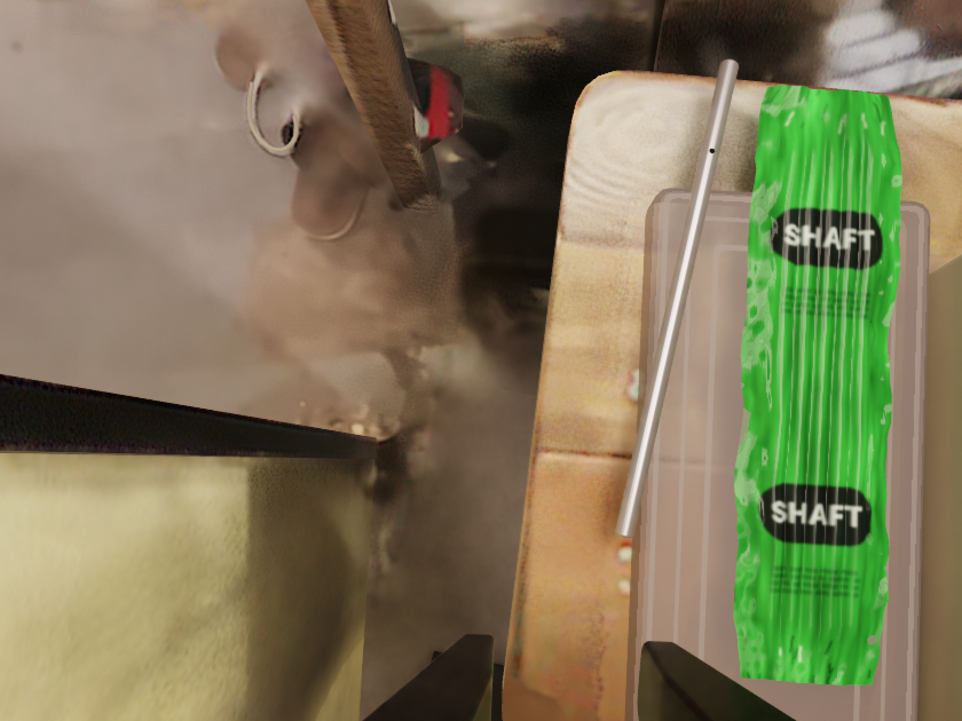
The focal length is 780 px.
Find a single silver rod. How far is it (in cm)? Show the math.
Location: (662, 366)
Edge pixels: (623, 536), (731, 59)
Apparent size = sqrt((731 - 623)**2 + (536 - 59)**2) = 489 px
Real size ~ 20.4 cm
Depth = focal length * real size / apparent size = 780 * 20.4 / 489 = 32.5 cm
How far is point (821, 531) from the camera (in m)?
0.32
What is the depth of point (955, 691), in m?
0.31
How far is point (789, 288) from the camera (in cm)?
32.4
